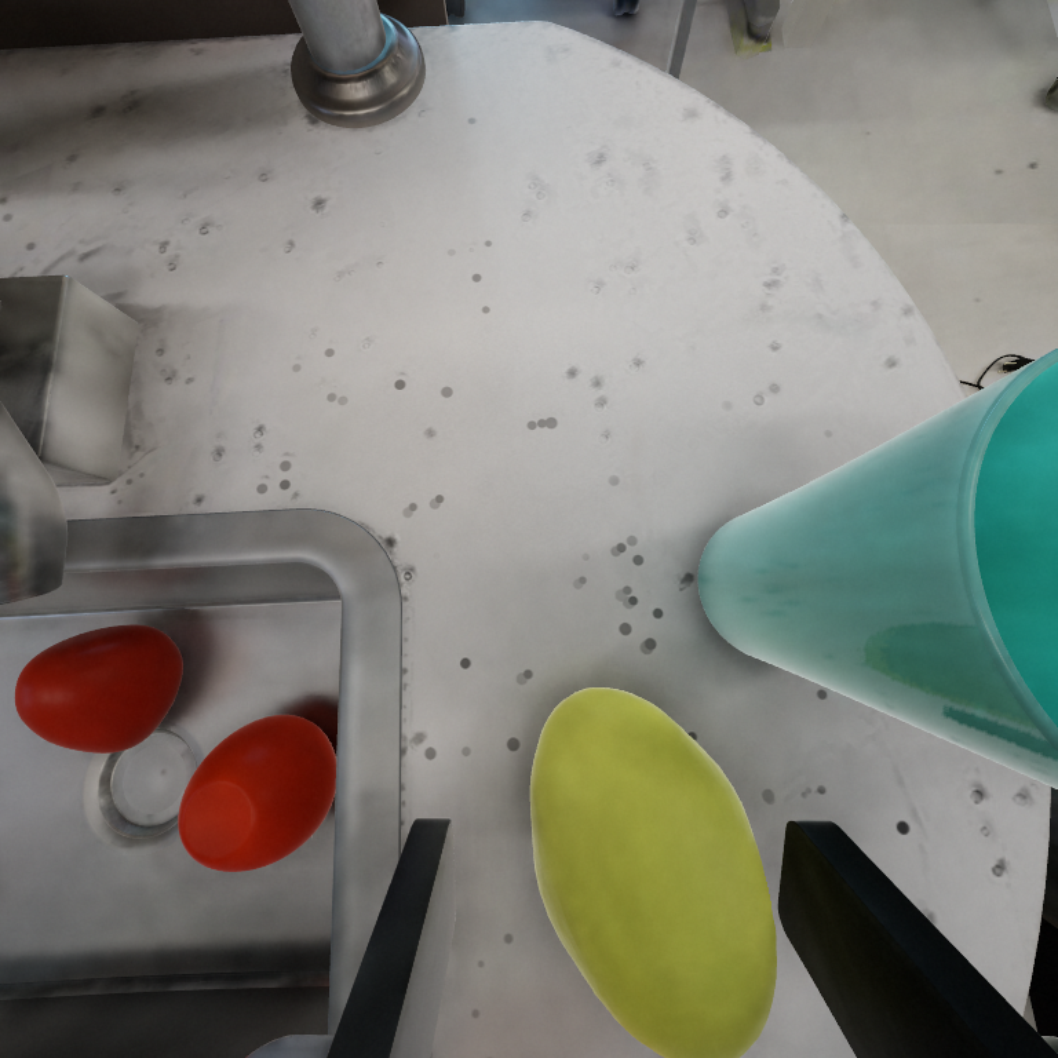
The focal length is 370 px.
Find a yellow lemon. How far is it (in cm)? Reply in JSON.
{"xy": [599, 781], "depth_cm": 6.1}
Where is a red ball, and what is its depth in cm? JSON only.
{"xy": [270, 794], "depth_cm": 12.1}
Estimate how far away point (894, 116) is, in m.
0.813
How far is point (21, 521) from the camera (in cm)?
7.6
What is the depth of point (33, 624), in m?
0.163
